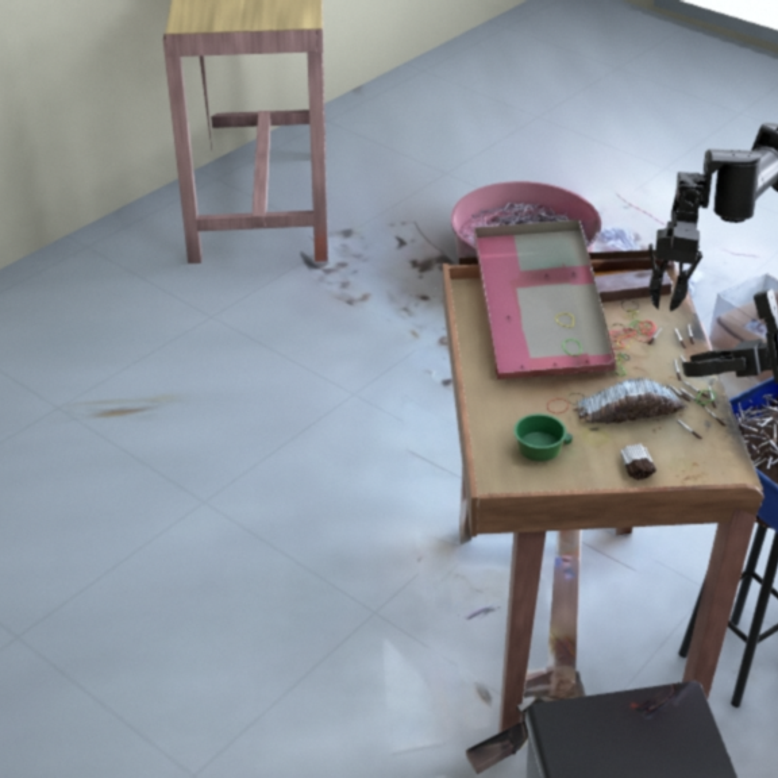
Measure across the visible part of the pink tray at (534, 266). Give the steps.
Physical size ≈ 24.9 cm
Opposite edges: (486, 308), (598, 289)
Size in the image = sqrt((598 - 486)^2 + (308 - 289)^2) = 114 px
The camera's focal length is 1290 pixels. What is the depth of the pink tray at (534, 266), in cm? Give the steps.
Distance = focal length * physical size / size in the image = 1290 * 24.9 / 114 = 281.8 cm
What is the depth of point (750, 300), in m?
4.07
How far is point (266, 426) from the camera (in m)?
3.70
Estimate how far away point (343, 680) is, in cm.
301.8
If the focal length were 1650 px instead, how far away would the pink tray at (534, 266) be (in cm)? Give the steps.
Distance = focal length * physical size / size in the image = 1650 * 24.9 / 114 = 360.4 cm
